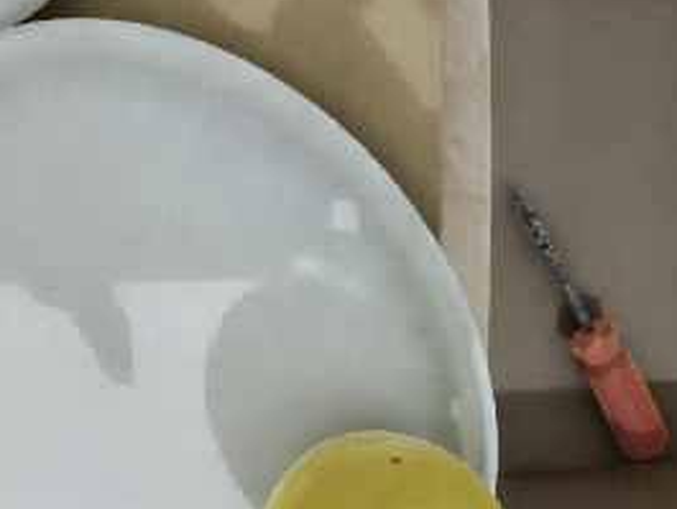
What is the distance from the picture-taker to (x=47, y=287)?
18.4 centimetres

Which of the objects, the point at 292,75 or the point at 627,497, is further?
the point at 627,497

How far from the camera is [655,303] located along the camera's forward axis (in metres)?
0.349

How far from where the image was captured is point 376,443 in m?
0.152

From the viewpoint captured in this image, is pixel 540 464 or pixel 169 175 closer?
pixel 169 175

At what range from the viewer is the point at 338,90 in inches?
6.95

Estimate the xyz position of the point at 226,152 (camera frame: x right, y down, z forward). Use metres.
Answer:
(-0.032, -0.029, 0.174)

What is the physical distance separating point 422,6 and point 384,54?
0.061 ft

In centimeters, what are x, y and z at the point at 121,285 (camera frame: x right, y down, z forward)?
(-6.6, 1.0, 18.2)

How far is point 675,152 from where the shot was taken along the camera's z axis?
0.335m

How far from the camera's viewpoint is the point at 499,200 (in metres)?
0.348

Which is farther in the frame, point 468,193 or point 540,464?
point 540,464

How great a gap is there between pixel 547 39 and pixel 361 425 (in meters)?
0.257

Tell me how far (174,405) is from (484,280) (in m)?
0.112

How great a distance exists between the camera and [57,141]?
178 millimetres

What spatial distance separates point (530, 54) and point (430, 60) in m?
0.191

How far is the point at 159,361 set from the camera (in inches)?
7.27
